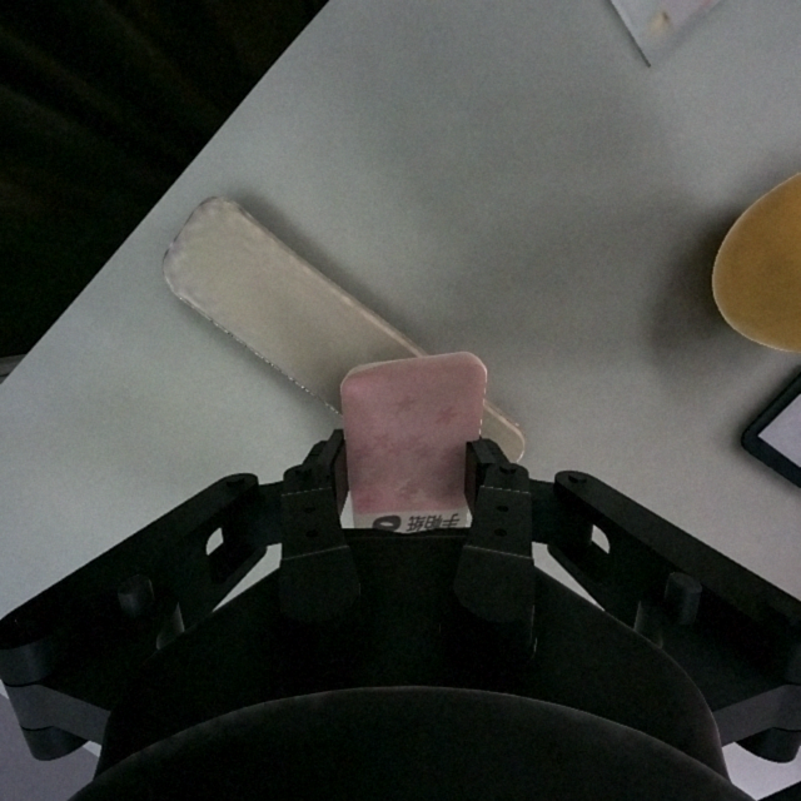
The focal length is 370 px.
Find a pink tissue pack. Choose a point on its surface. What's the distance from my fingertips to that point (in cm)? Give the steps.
Where the fingertips would meet: at (405, 454), depth ≈ 15.2 cm
Pink tissue pack: at (414, 433), depth ≈ 13.5 cm
Forward = object depth − fingertip depth = 13.5 − 15.2 = -1.7 cm
Right of the fingertips ≈ 0.3 cm
Down from the fingertips ≈ -1.0 cm
Total distance = √(forward² + right² + down²) = √((-1.7)² + 0.3² + (-1.0)²) = 2.0 cm
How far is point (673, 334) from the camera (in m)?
0.196
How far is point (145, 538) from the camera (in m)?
0.080
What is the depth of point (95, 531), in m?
0.233
